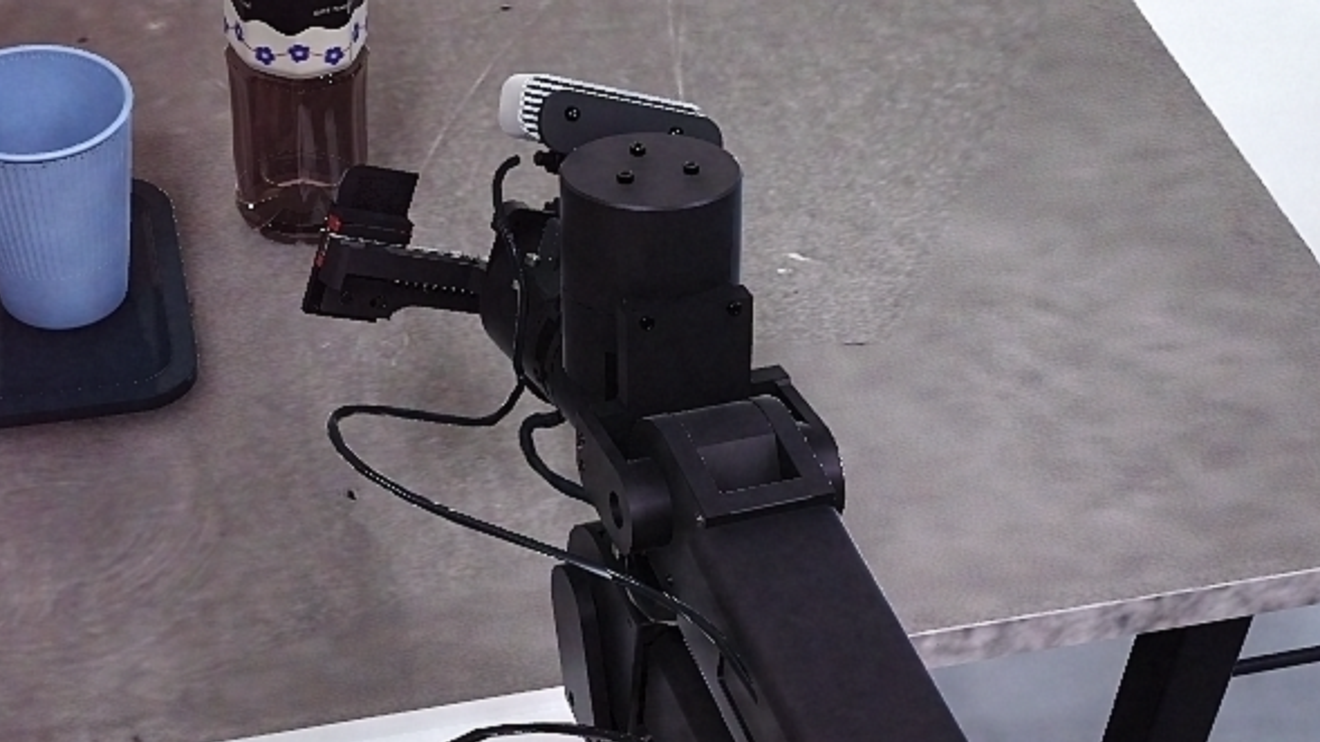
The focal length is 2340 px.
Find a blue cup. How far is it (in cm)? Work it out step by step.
Pixel: (21, 133)
Edges: (49, 44), (49, 329)
Size in the image = 329 - 44 = 285 px
Real size ≈ 12.5 cm
Depth = focal length · real size / size in the image = 2340 · 12.5 / 285 = 102.6 cm
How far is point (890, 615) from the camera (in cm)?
71.5
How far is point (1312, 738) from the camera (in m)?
1.990
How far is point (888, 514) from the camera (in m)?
1.045
